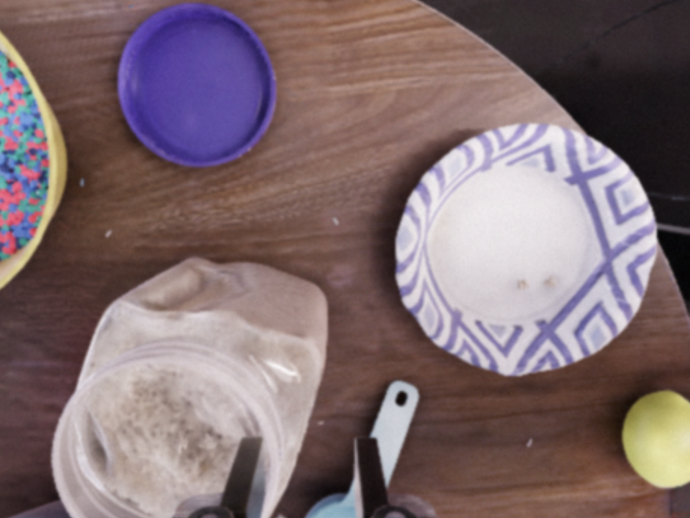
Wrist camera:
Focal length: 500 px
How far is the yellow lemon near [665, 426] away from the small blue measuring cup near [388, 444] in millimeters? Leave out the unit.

168

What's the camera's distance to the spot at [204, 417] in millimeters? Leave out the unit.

224

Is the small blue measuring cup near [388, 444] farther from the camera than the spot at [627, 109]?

no

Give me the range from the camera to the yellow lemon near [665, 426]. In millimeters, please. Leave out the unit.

311

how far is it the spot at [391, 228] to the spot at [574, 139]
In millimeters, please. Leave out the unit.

117

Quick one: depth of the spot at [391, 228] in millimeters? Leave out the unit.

326

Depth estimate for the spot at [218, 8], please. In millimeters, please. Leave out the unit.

288

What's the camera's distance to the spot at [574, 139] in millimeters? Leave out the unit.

280

